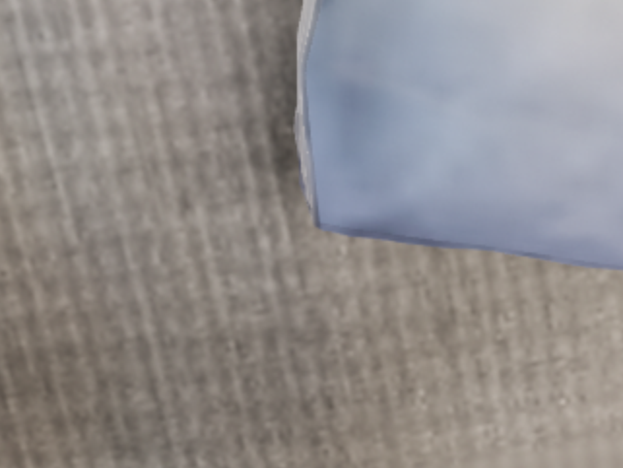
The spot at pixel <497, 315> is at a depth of 13 inches.
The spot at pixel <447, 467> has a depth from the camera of 14 inches.
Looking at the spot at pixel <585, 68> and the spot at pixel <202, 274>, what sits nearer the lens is the spot at pixel <585, 68>.
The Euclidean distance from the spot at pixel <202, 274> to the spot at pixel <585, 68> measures 6 inches.
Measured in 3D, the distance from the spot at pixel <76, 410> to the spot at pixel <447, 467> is 5 inches.
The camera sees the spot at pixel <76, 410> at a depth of 13 inches.
